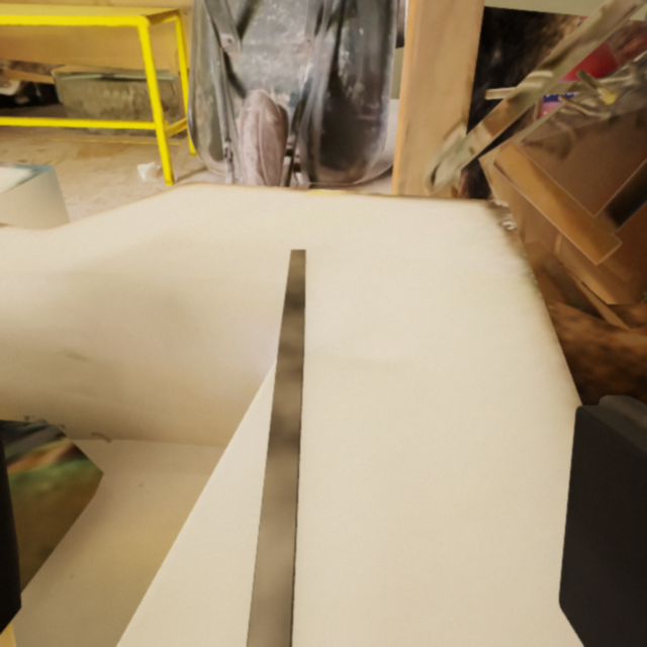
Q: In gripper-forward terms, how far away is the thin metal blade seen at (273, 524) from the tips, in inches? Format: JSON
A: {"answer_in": 1.6}
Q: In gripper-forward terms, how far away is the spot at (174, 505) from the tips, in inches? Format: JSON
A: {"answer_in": 5.3}
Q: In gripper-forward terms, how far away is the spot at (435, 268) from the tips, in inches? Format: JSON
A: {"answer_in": 5.8}
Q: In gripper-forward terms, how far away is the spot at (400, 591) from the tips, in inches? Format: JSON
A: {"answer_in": 1.2}
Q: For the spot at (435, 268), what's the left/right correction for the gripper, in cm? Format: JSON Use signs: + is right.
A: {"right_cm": 4.8}
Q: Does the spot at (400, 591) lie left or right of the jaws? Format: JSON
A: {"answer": "right"}
